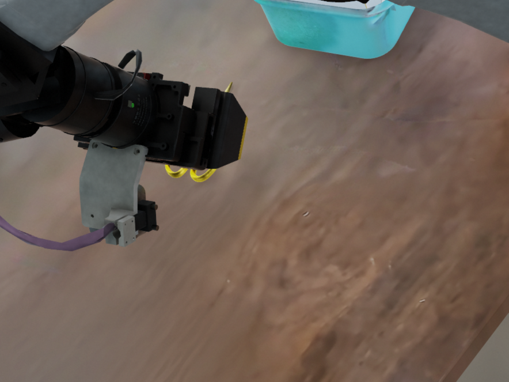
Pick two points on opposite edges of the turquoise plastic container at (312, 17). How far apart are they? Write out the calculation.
Real span ≈ 11.8 cm
Edge pixels: (262, 7), (400, 35)
Span in pixels = sqrt((400 - 262)^2 + (35 - 7)^2) = 141 px
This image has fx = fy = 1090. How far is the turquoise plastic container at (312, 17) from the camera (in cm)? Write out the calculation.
Distance from the camera = focal length * real span / span in pixels = 1090 * 11.8 / 141 = 91.2 cm
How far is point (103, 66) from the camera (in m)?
0.781
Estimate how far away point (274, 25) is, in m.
0.946
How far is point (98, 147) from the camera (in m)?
0.841
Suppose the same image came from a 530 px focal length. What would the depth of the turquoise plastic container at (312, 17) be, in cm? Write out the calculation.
Distance from the camera = focal length * real span / span in pixels = 530 * 11.8 / 141 = 44.4 cm
